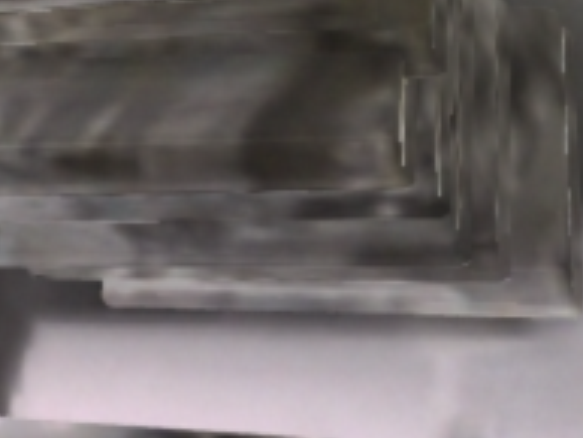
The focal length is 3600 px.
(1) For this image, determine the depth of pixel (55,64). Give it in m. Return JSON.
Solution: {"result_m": 1.28}
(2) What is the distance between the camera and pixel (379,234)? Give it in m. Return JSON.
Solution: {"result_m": 1.29}
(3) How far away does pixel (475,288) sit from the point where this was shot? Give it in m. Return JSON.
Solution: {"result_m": 1.35}
